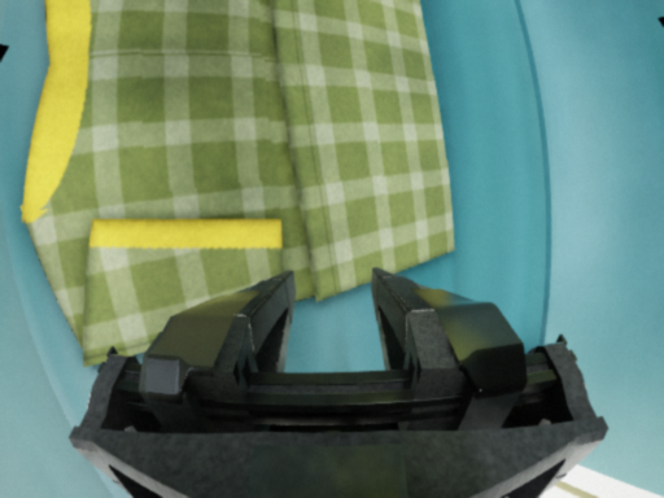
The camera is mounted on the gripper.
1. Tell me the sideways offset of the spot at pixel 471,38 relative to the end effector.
Right: 0.15 m
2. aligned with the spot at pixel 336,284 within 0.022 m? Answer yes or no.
No
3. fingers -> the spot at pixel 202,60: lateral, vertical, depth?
Left: 0.08 m, up: 0.11 m, forward: 0.06 m
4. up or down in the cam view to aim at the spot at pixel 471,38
Up
